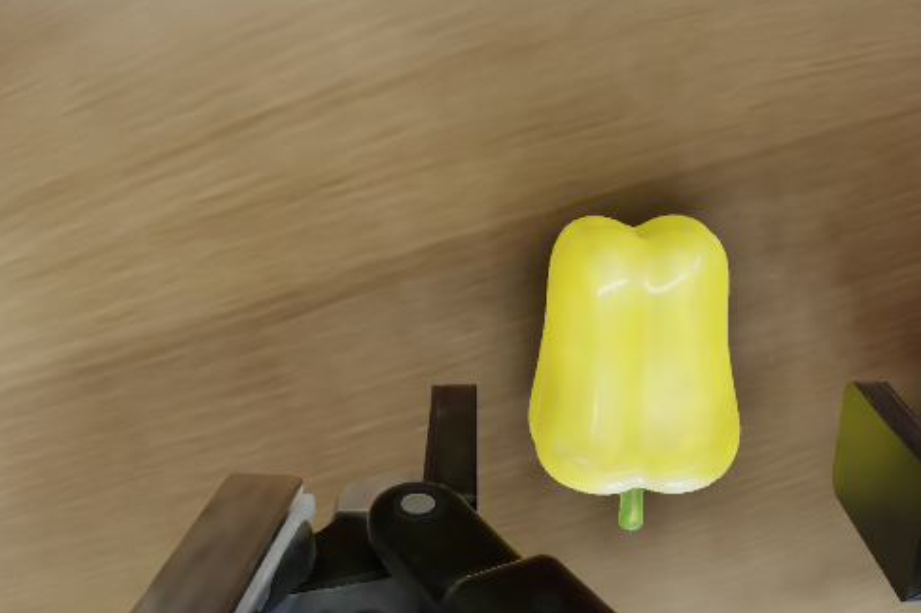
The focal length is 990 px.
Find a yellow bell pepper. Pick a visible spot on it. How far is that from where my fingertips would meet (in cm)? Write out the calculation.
Where the fingertips would meet: pixel (657, 418), depth ≈ 17.1 cm
Yellow bell pepper: pixel (655, 303), depth ≈ 19.2 cm
Forward = object depth − fingertip depth = 19.2 − 17.1 = 2.1 cm
Right of the fingertips ≈ 0.4 cm
Down from the fingertips ≈ -2.2 cm
Distance = √(forward² + right² + down²) = √(2.1² + 0.4² + (-2.2)²) = 3.1 cm
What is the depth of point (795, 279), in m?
0.23
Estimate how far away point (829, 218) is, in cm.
22.3
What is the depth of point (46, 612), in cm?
26.8
